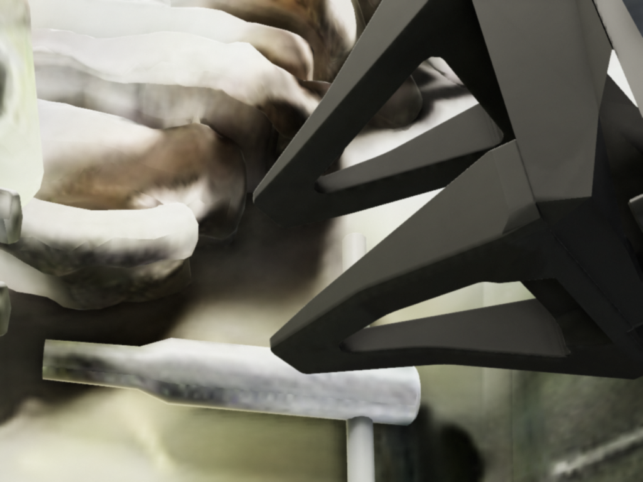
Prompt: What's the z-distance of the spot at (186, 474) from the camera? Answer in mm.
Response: Around 282 mm

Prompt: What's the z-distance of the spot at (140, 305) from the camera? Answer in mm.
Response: Around 303 mm

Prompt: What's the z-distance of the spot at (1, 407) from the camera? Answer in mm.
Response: Around 280 mm

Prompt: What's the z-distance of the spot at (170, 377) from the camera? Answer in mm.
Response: Around 275 mm

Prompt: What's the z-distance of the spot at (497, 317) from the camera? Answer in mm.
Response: Around 250 mm

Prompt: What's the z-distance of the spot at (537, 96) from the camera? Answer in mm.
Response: Around 211 mm

